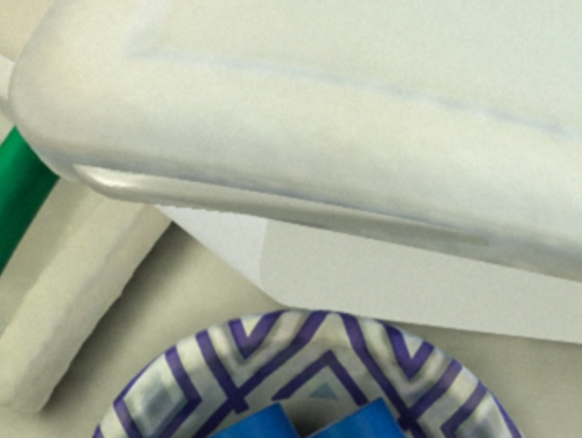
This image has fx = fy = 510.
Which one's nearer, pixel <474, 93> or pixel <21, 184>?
Pixel <474, 93>
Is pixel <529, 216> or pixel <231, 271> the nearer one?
Pixel <529, 216>
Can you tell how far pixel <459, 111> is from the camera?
Approximately 0.076 m
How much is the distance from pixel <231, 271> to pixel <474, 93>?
Approximately 0.134 m
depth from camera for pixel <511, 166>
Approximately 0.072 m
